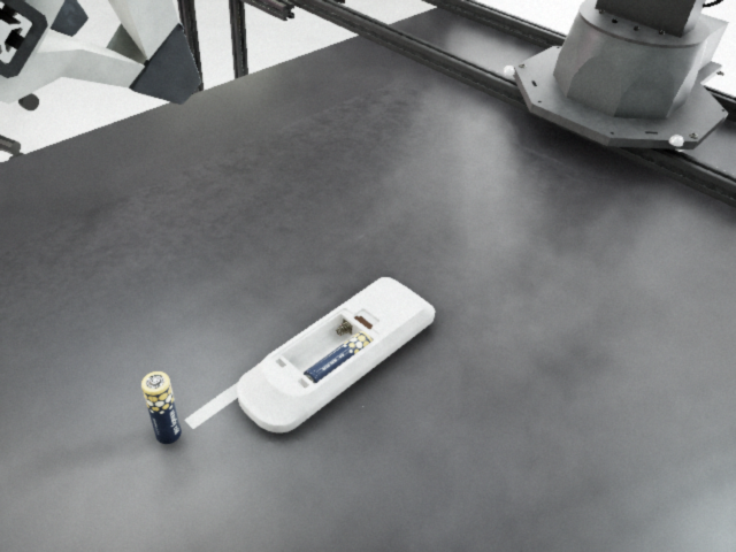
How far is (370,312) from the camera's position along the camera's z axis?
1.361 feet

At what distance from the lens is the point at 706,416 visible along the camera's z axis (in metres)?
0.397

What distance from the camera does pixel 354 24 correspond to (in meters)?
0.802

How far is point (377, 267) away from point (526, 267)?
0.388 feet

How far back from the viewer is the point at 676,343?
1.452 ft

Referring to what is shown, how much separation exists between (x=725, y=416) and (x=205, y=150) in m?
0.469

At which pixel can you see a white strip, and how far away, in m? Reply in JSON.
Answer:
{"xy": [207, 408], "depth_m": 0.373}

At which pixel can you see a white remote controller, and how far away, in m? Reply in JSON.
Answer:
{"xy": [393, 322], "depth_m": 0.410}

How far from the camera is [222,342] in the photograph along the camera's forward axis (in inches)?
16.22

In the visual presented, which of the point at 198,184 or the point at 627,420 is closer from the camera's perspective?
the point at 627,420

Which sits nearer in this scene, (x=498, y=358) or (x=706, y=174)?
(x=498, y=358)

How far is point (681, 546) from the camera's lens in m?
0.333

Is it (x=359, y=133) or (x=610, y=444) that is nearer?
(x=610, y=444)

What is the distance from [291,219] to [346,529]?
0.265 m

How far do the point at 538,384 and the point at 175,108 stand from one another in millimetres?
450

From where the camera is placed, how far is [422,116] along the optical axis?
25.84 inches

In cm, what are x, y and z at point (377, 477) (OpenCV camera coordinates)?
(0.5, 11.3, 34.9)

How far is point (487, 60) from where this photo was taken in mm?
774

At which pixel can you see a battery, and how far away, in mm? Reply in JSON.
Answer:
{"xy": [163, 430], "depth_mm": 343}

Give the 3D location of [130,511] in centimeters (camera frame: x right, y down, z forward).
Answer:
(-12.4, 12.3, 32.4)
